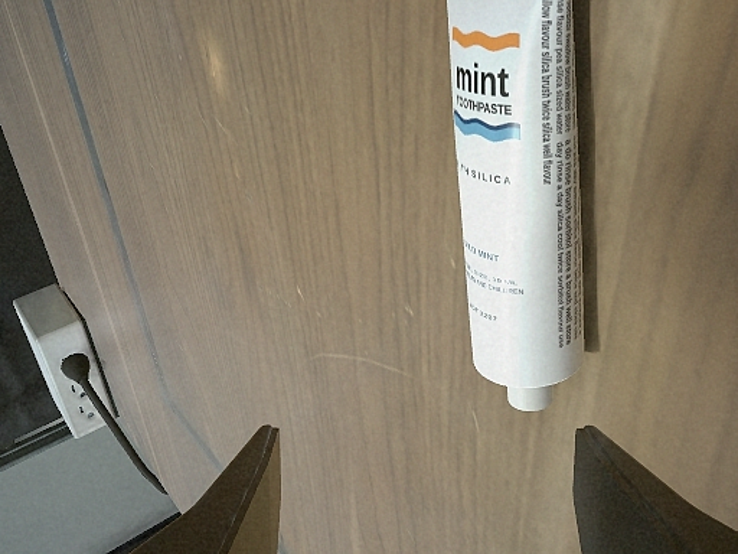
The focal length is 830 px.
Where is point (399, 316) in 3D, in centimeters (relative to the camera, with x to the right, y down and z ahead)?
(0.9, 1.2, 24.6)

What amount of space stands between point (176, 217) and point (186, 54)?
11.1 cm

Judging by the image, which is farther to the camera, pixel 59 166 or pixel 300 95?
pixel 59 166

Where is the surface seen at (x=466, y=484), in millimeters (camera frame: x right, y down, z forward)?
(30, 64, 256)

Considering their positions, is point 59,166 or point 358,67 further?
point 59,166

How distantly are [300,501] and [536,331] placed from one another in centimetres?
28.4

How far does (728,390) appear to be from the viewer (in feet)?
0.496

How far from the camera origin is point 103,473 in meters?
1.946

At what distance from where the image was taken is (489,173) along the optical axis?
155 mm

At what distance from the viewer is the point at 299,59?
0.760 ft

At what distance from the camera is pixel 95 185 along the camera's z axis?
0.504 metres

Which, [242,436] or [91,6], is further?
[242,436]

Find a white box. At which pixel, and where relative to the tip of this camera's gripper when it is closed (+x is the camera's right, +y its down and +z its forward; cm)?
(71, 351), offset (-28.6, 4.1, 64.8)

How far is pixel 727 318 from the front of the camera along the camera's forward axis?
14.5cm

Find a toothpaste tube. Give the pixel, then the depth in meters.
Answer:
(522, 328), 0.165 meters

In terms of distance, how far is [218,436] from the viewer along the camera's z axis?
514 millimetres

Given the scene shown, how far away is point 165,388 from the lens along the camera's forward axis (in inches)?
23.27

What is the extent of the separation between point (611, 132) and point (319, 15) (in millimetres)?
95
